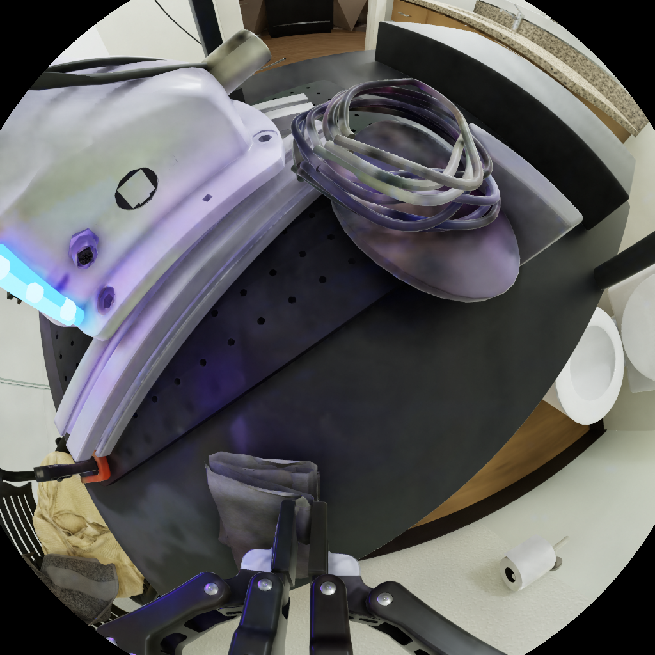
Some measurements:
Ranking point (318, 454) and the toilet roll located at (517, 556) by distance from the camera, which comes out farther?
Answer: the toilet roll located at (517, 556)
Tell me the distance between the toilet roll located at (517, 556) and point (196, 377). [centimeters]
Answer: 71.6 cm
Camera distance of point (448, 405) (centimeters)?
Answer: 17.1 cm
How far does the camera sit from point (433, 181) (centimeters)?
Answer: 10.3 cm
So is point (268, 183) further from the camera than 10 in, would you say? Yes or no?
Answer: no
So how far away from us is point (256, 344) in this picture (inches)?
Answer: 6.7 in
